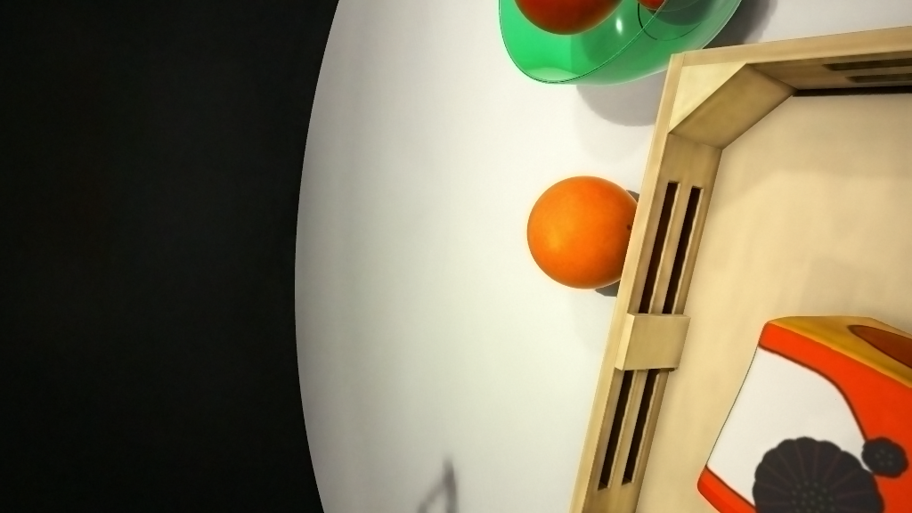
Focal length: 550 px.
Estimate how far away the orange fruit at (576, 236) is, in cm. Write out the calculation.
Real span ≈ 6.6 cm
Endpoints: (566, 285), (590, 176)
Apparent span = √((590 - 566)² + (285 - 176)²) = 112 px
Depth = focal length × real span / apparent span = 550 × 6.6 / 112 = 32.4 cm
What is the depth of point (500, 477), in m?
0.45
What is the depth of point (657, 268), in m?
0.30
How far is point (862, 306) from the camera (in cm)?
24.2
